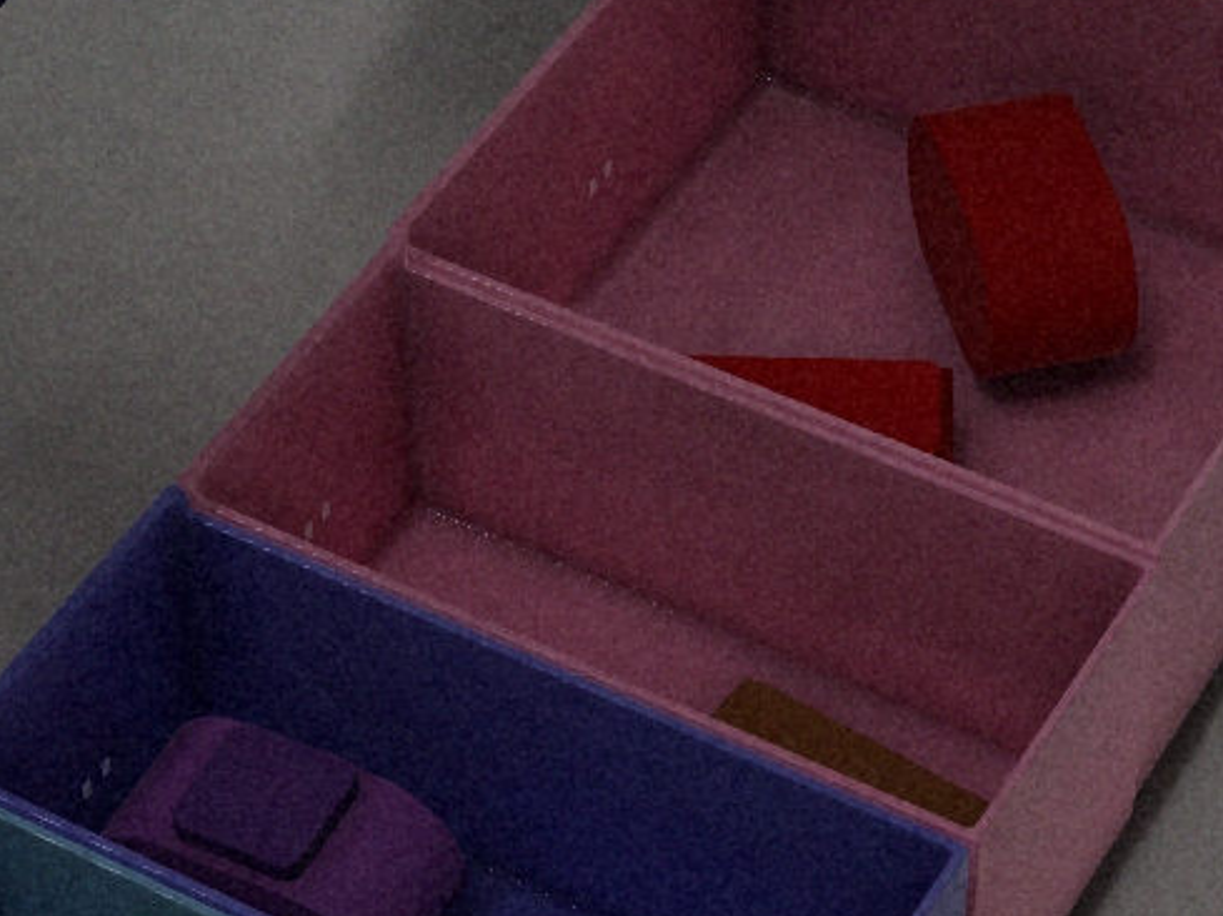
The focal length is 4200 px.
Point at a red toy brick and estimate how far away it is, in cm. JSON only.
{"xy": [1034, 284], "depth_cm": 86.0}
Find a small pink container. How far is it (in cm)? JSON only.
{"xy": [1016, 676], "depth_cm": 80.6}
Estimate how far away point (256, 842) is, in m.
0.754
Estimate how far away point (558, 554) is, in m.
0.857
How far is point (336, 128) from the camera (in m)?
0.952
